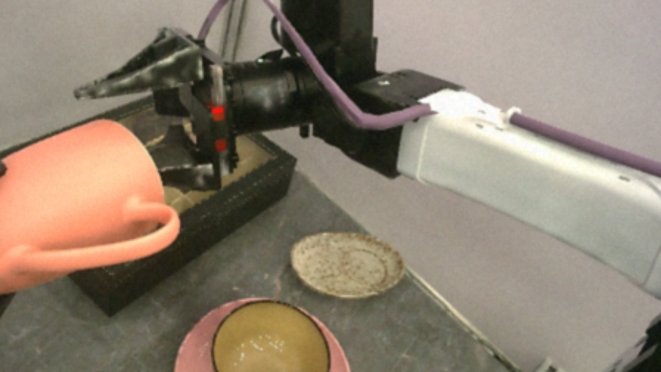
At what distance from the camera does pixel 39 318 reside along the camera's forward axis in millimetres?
611

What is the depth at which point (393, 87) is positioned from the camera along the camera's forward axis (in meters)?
0.380

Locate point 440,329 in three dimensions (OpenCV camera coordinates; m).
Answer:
(0.151, 0.198, 0.761)

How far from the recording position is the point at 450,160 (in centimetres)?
35.3

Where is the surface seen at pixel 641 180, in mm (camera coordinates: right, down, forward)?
(165, -3, 294)

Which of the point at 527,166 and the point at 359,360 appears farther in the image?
the point at 359,360

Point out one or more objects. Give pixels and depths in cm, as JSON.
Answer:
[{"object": "brown bowl", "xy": [267, 338], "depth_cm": 65.0}, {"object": "pink mug", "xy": [22, 219], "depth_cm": 27.8}, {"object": "speckled ceramic plate", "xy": [363, 256], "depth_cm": 80.6}]

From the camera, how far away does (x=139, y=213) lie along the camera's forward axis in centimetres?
32.4

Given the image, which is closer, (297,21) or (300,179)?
(297,21)

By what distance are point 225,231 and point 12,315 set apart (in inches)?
10.75

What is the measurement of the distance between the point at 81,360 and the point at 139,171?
14.36 inches

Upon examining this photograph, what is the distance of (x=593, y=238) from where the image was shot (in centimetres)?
30.9

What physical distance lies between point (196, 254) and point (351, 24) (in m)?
0.442

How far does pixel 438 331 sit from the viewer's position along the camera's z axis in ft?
2.487

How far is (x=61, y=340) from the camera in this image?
0.600m

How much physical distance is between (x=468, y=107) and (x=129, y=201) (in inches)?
8.84

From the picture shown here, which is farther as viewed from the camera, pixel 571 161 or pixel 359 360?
pixel 359 360

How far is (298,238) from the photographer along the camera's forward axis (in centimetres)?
81.1
